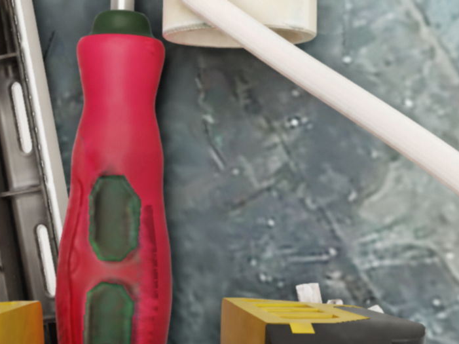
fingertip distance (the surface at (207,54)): 3 inches
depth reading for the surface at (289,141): 7 inches
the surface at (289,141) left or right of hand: right
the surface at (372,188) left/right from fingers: right: 2 inches
